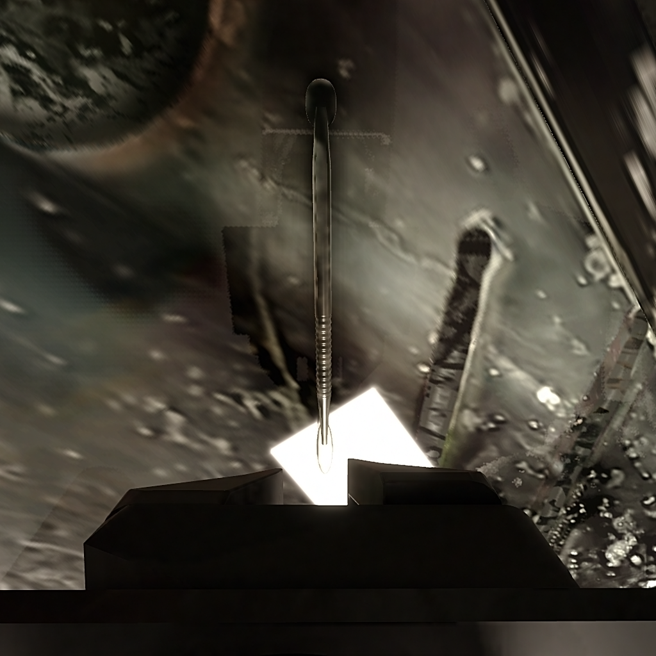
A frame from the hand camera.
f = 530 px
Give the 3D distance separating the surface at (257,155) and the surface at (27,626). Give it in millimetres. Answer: My estimate is 127 mm.
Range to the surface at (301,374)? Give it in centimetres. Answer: Approximately 18.1 cm.
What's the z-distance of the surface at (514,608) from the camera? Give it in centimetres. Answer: Somewhere near 6.3 cm.
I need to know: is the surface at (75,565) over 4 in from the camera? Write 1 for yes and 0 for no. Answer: 1
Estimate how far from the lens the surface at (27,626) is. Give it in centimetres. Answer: I'd estimate 6.0 cm.
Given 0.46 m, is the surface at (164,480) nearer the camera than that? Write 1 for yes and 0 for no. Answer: 1
